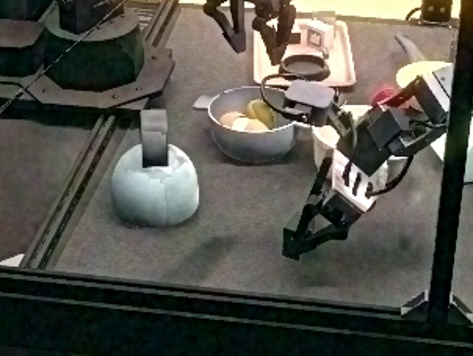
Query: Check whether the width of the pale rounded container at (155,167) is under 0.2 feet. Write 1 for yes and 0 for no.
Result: 0
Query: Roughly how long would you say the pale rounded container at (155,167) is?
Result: ~0.4 feet
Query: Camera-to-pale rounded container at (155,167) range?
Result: ~4.2 feet
